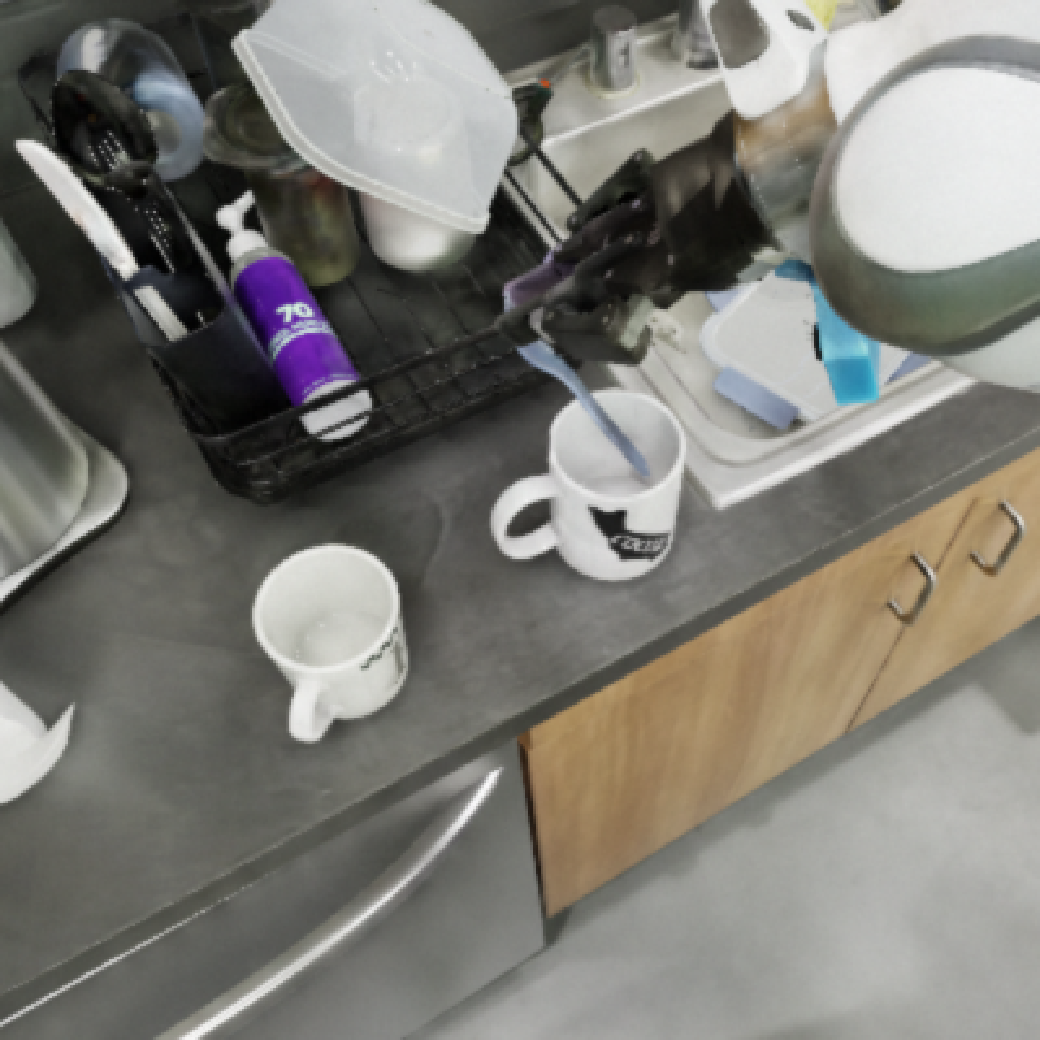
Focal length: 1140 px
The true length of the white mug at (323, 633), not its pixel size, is 11.2 centimetres.
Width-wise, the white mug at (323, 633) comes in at 7.5 centimetres.
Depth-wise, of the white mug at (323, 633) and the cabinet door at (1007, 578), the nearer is the white mug.
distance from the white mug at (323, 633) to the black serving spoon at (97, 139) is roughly 35.1 centimetres
